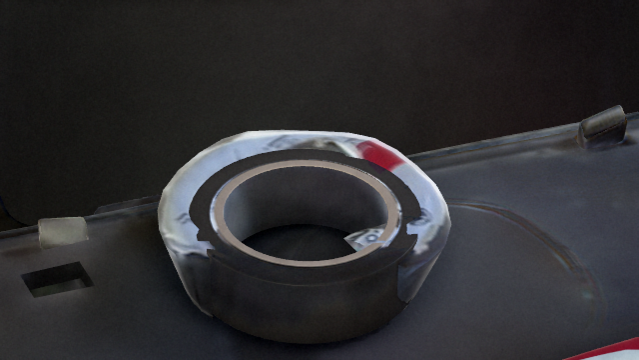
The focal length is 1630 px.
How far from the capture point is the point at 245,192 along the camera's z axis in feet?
1.243

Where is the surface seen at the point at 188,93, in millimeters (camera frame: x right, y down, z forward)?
(-55, -36, 685)

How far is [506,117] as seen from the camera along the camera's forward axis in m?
0.754

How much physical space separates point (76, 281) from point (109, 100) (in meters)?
0.297

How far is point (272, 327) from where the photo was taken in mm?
353

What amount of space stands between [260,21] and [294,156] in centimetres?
30.0

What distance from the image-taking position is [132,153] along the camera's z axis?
0.691m

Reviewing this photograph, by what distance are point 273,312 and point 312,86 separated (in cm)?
36.2

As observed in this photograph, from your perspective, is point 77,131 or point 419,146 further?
point 419,146

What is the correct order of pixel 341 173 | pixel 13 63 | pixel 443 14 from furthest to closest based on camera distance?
pixel 443 14 → pixel 13 63 → pixel 341 173

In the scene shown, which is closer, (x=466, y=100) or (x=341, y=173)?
(x=341, y=173)

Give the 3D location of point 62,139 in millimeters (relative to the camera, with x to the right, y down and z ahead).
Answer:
(-106, -17, 675)

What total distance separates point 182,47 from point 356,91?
0.284ft

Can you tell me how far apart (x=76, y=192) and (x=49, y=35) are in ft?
0.253

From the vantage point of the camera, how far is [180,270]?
361mm

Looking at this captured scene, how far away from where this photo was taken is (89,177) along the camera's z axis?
0.690 metres

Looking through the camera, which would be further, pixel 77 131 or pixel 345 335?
pixel 77 131

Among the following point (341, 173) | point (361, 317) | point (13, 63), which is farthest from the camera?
point (13, 63)

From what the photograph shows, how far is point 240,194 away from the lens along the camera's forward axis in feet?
1.238

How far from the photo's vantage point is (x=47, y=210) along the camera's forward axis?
2.270 ft

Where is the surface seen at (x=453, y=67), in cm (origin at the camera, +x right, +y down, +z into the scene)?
(6.0, -5.0, 72.8)

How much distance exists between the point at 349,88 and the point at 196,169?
335 mm

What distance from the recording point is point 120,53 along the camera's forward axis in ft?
2.176
